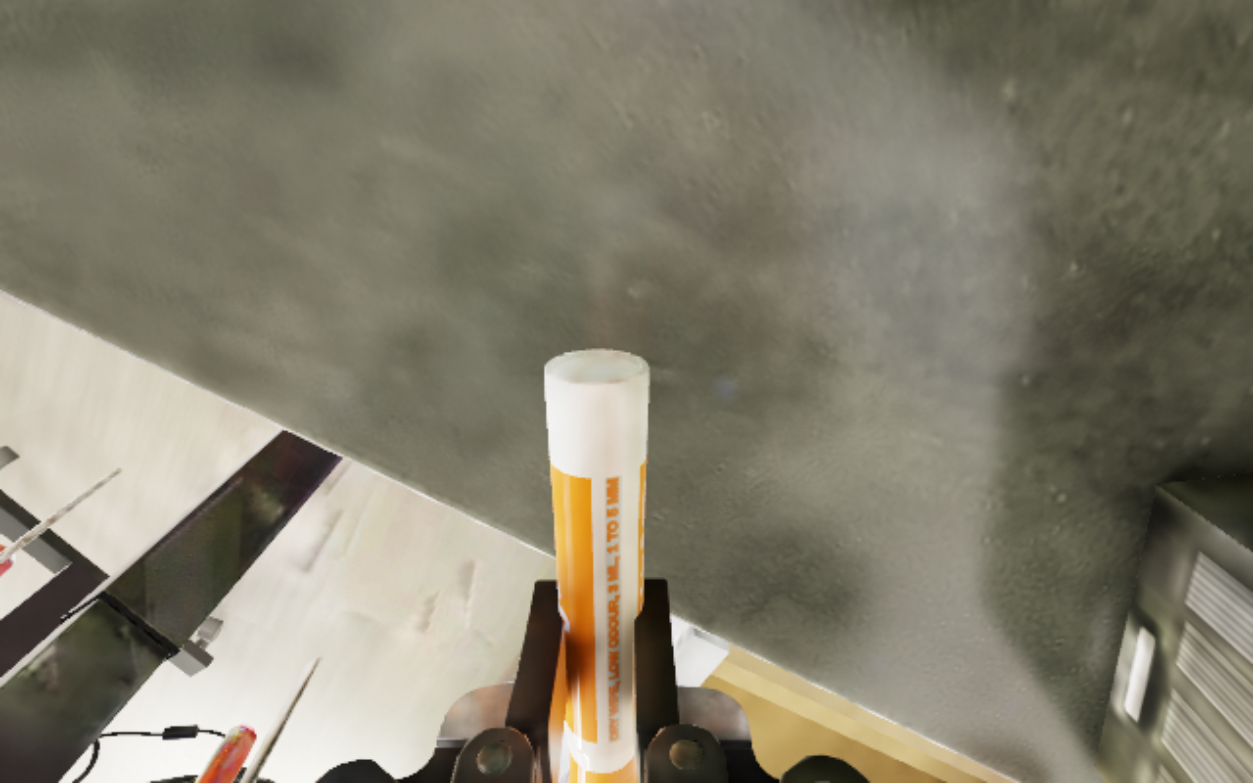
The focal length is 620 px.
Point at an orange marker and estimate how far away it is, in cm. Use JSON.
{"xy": [613, 494], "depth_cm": 10.6}
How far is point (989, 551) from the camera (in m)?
0.198
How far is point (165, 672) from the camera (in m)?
1.426
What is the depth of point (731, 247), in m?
0.161
